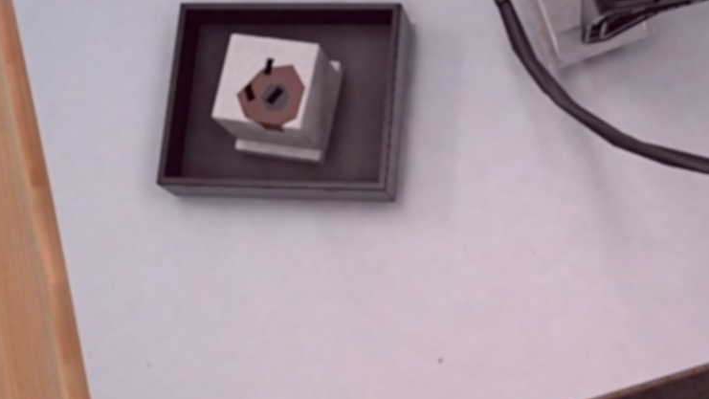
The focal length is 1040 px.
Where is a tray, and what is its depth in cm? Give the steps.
Pixel: (365, 142)
Endpoints: (167, 95), (403, 102)
Span in the image = √((403 - 167)² + (102 - 95)²) = 236 px
Real span ≈ 12.3 cm
Distance = focal length · real span / span in the image = 1040 · 12.3 / 236 = 54.2 cm
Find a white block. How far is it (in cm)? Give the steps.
Pixel: (299, 82)
Endpoints: (219, 85), (334, 110)
Span in the image = √((334 - 219)² + (110 - 85)²) = 118 px
Real span ≈ 6.1 cm
Distance = focal length · real span / span in the image = 1040 · 6.1 / 118 = 53.8 cm
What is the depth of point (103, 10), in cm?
58.1
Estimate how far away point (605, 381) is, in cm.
49.6
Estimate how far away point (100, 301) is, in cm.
54.2
